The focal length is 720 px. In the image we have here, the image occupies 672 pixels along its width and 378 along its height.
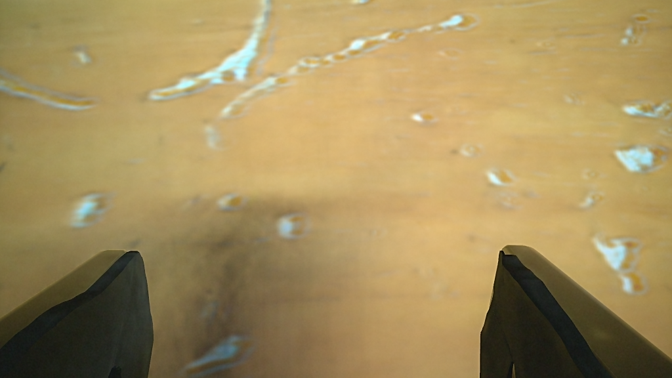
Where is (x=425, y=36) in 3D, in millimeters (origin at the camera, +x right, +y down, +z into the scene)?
(23, -39, 184)

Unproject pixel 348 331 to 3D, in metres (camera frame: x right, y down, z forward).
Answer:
(0.003, 0.030, 0.152)

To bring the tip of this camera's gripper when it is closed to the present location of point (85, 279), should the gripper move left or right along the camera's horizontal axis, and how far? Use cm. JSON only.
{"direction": "left", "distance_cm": 2.5}

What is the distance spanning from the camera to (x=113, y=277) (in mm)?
80

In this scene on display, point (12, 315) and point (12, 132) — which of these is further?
point (12, 132)

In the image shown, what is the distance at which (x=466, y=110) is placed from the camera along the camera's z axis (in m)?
0.17

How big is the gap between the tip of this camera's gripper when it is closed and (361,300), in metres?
0.06

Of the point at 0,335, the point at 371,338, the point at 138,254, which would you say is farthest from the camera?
the point at 371,338

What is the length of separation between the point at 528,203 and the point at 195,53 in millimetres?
89

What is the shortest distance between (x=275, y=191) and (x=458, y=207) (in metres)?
0.04

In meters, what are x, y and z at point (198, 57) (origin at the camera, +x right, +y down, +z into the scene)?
(-0.034, -0.033, 0.181)

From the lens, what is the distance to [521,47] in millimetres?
183

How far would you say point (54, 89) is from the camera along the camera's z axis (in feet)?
0.58

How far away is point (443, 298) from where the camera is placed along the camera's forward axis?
15.5cm

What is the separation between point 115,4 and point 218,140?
4.9 cm

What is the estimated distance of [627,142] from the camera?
17.2cm

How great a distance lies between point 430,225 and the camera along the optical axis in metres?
0.16

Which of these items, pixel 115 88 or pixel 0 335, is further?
pixel 115 88

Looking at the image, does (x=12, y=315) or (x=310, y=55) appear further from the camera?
(x=310, y=55)

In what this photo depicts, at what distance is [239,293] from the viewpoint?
15.6cm

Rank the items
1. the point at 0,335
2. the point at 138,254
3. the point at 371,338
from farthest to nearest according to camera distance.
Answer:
the point at 371,338
the point at 138,254
the point at 0,335

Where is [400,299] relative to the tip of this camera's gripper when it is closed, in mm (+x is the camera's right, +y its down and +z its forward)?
(17, 10, 61)

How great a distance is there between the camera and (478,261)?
15.9cm

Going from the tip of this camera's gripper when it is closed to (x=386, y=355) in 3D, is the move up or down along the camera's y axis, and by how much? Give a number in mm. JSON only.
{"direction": "down", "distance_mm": 21}

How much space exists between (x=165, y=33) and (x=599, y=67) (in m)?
0.11

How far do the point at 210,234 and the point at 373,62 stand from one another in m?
0.06

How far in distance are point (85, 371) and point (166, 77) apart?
0.12 m
